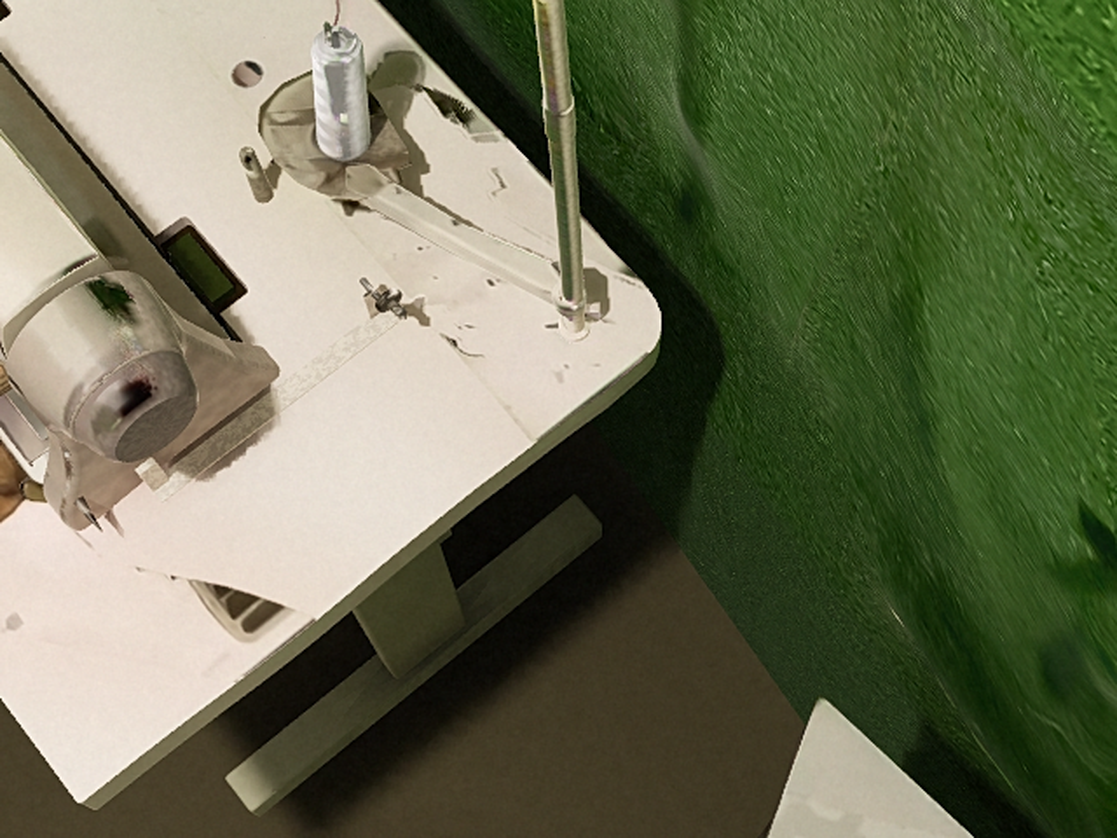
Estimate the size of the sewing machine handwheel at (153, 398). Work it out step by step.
Actual size ≈ 7.9 cm
Edges: (89, 447), (190, 372)
Size in the image = √((190 - 89)² + (447 - 372)²) = 126 px
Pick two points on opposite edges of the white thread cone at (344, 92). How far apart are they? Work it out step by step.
Actual size ≈ 3.8 cm
Edges: (314, 95), (366, 91)
Size in the image = √((366 - 314)² + (95 - 91)²) = 52 px
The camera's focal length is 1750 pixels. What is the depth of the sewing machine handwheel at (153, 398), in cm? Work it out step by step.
Distance = focal length · actual size / size in the image = 1750 · 7.9 / 126 = 109.7 cm
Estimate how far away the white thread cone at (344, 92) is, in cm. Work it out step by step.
Distance = focal length · actual size / size in the image = 1750 · 3.8 / 52 = 127.9 cm
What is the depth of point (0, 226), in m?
1.11
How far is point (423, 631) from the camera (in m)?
1.85
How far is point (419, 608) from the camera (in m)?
1.77
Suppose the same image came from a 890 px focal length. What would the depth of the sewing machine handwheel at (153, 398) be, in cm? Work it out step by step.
Distance = focal length · actual size / size in the image = 890 · 7.9 / 126 = 55.8 cm
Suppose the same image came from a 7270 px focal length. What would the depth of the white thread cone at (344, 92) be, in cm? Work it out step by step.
Distance = focal length · actual size / size in the image = 7270 · 3.8 / 52 = 531.3 cm
